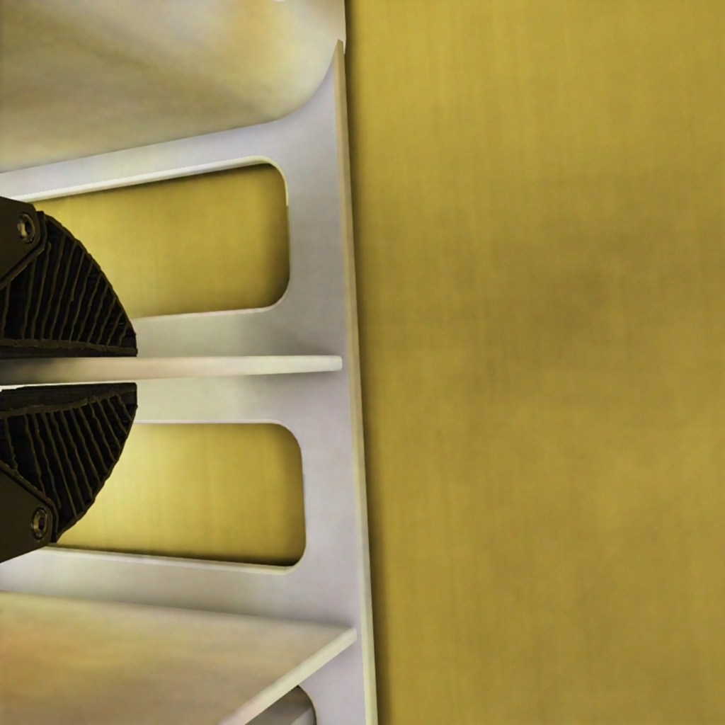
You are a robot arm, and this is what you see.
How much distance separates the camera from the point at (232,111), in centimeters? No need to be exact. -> 26cm
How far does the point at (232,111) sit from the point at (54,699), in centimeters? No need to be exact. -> 17cm
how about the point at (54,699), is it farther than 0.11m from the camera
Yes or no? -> yes
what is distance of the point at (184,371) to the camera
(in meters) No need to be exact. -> 0.19m
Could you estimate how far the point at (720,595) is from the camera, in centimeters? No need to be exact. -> 24cm
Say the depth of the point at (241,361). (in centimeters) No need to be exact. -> 21cm
